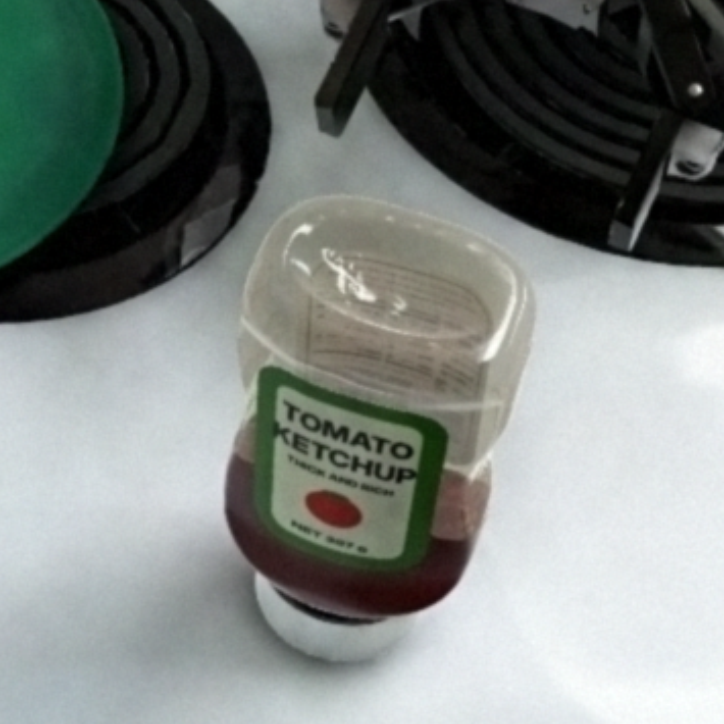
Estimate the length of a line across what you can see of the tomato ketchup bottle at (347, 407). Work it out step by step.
Real size ~ 6.8 cm
Opposite edges: (241, 378), (493, 447)
Apparent size = sqrt((493 - 241)**2 + (447 - 378)**2) = 261 px
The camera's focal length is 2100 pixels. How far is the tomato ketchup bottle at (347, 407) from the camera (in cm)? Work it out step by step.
Distance from the camera = focal length * real size / apparent size = 2100 * 6.8 / 261 = 54.7 cm
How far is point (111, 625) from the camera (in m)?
0.622
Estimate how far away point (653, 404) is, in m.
0.701
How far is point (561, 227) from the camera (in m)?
0.733
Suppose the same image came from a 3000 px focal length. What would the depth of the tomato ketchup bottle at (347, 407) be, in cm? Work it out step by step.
Distance from the camera = focal length * real size / apparent size = 3000 * 6.8 / 261 = 78.2 cm
